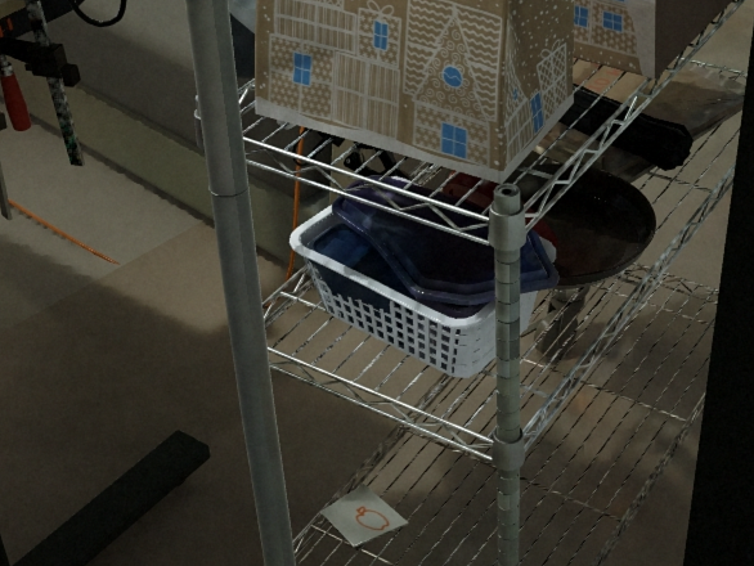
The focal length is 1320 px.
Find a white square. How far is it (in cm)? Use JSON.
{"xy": [368, 510], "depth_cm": 195.3}
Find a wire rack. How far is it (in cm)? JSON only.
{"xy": [514, 232], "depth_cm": 126.7}
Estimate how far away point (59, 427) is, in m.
2.479
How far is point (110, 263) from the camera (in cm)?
290.2
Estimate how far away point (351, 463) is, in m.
2.384
